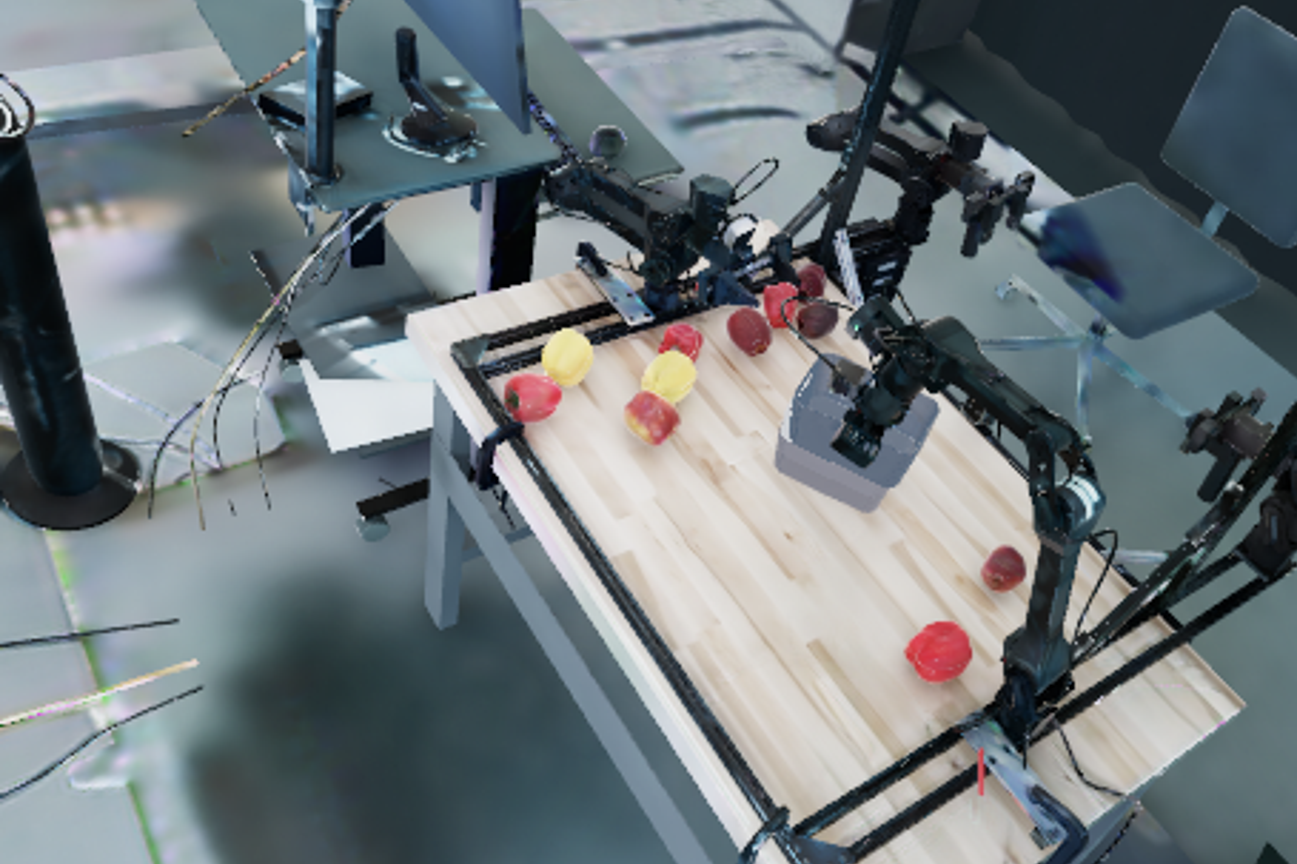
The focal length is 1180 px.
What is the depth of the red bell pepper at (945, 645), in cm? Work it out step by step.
True size ≈ 8.8 cm
Edge pixels: (918, 674), (963, 628)
Size in pixels = sqrt((963 - 918)^2 + (674 - 628)^2) = 64 px
Depth = focal length * true size / size in pixels = 1180 * 8.8 / 64 = 162.2 cm
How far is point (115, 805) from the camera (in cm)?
210.1
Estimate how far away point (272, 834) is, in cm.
212.0
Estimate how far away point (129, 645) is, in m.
2.322
